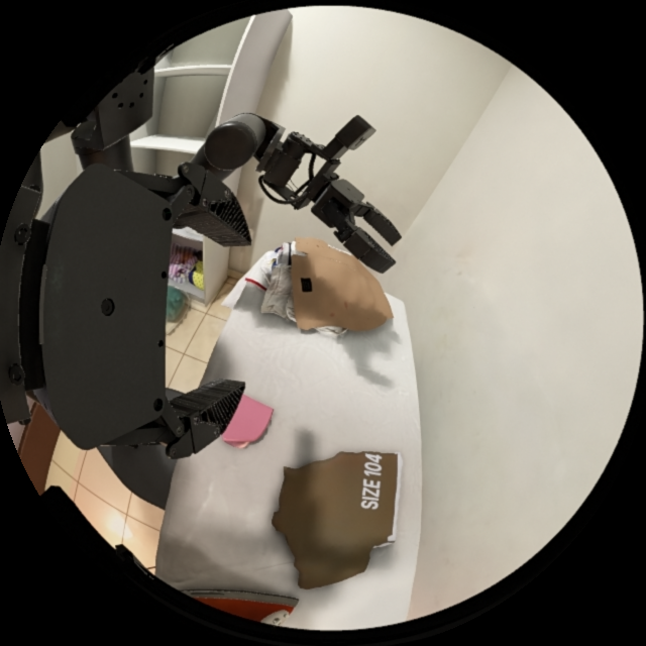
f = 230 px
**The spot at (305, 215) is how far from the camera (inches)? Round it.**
approximately 54 in

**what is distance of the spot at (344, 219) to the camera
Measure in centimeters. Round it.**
approximately 28 cm

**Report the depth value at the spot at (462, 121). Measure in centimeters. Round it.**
approximately 74 cm

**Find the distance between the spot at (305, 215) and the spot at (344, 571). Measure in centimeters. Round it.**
approximately 160 cm

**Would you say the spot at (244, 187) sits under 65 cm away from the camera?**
no

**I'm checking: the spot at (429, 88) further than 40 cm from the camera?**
yes

